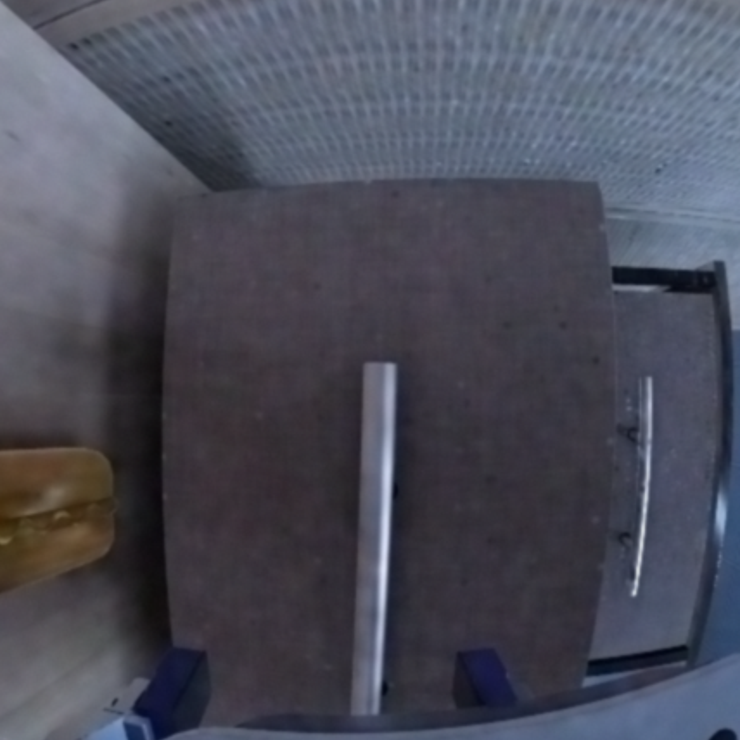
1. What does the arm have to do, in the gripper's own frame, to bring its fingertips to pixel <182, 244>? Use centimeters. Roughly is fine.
Left: 7 centimeters, up: 15 centimeters, forward: 9 centimeters
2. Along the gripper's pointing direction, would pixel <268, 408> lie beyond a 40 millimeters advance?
Yes
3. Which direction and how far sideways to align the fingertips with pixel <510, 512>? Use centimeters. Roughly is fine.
Right: 7 centimeters
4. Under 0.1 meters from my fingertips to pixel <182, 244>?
No
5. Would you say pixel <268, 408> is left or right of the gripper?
Left
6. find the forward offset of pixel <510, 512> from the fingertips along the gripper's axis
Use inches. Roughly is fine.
2 inches
